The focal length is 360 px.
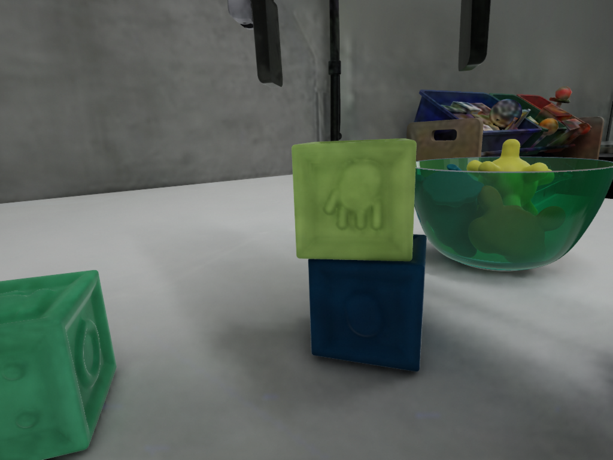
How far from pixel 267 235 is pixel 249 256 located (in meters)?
0.075

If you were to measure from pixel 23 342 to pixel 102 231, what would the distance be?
0.402 m

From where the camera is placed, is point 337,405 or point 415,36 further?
point 415,36

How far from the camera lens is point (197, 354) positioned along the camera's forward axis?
0.195 metres

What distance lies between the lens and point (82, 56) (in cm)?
79.0

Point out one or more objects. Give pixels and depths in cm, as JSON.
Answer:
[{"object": "dark blue block", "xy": [363, 297], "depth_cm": 17.1}, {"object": "light green block", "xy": [375, 202], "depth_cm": 16.0}]

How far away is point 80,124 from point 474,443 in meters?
0.938

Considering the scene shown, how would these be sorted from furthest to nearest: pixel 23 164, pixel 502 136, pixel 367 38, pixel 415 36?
pixel 415 36 > pixel 367 38 > pixel 502 136 > pixel 23 164

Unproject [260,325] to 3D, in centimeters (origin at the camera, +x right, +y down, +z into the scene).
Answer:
(-2.8, 5.8, 22.2)

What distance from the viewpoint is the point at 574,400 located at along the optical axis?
0.151 metres

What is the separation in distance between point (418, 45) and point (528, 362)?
5.043ft

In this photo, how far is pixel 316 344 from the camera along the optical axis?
0.607 feet

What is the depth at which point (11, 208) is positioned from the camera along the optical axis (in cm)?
69.8

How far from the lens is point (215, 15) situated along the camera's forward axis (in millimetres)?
917

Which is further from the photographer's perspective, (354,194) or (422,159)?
(422,159)

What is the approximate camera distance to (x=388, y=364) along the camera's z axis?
17.5 cm

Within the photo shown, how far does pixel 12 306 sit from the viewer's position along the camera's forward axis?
0.443 feet

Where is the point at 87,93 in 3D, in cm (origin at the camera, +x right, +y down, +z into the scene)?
(-48.7, -30.3, 80.7)
